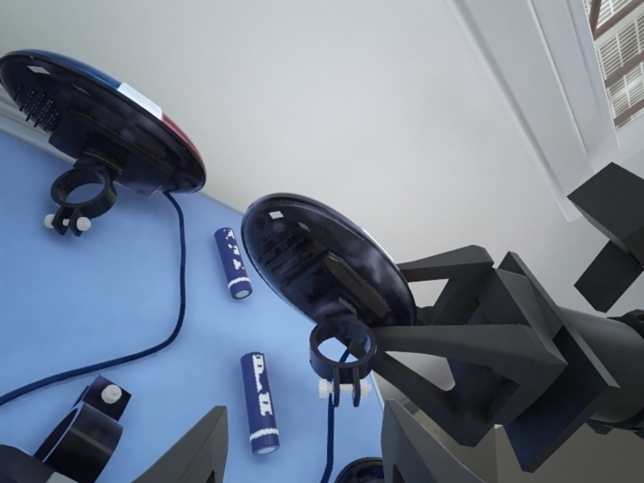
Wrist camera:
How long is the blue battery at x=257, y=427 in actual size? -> 51mm
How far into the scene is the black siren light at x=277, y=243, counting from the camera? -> 168mm
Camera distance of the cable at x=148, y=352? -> 183mm
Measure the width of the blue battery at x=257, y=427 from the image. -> 13mm
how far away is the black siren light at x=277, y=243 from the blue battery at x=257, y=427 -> 94mm
